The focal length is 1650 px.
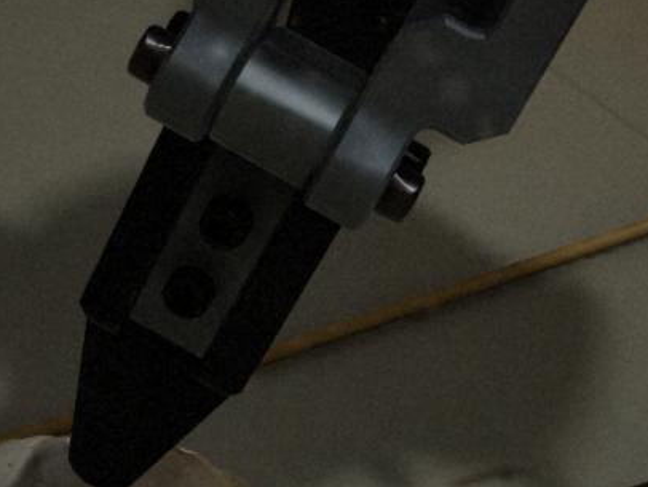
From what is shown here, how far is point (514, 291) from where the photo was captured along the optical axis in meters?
0.352

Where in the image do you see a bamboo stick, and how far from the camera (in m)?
(280, 355), 0.325 m

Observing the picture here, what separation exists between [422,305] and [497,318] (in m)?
0.016

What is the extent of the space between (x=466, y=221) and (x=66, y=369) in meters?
0.103

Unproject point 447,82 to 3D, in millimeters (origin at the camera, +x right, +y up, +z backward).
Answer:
(11, 14, -145)

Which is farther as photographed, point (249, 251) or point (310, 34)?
point (310, 34)

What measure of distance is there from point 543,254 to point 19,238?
0.376 ft

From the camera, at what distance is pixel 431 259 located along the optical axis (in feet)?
1.187

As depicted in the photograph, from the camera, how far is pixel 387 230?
371 mm

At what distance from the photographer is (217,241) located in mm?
165

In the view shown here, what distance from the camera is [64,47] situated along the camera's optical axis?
0.445 m

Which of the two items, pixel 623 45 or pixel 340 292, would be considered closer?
pixel 340 292

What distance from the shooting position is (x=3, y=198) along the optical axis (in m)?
0.377

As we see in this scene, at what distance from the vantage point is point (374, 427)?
0.312 meters

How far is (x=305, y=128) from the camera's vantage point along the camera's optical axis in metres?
0.145

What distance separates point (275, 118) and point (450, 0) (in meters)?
0.023

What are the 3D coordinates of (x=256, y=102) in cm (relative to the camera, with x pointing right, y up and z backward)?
(-0.6, 1.2, -14.5)

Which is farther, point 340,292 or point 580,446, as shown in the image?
point 340,292
